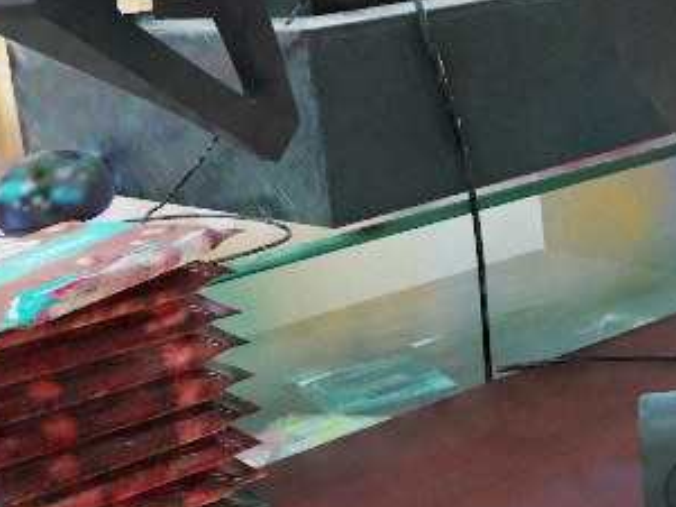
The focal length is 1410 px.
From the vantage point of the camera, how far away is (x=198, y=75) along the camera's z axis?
0.300 m

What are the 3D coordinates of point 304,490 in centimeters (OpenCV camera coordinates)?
(-1.5, 11.0, 66.3)

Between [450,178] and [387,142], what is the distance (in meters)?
0.046

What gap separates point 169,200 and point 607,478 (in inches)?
13.20

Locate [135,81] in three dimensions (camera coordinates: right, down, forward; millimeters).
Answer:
(-41, -35, 289)

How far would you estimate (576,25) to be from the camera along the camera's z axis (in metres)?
0.782

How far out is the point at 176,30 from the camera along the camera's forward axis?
791 millimetres

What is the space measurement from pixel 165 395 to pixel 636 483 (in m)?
0.212

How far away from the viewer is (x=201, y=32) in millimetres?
767

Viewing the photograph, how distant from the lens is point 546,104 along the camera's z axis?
776mm

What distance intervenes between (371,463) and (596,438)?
109 mm

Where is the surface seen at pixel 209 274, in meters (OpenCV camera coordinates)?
(-0.051, 0.008, 0.568)

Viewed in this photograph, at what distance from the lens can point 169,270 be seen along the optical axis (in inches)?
21.88

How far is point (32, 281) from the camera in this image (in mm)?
508

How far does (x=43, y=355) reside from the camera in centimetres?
53.6

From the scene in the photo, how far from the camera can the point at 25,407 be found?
1.751ft
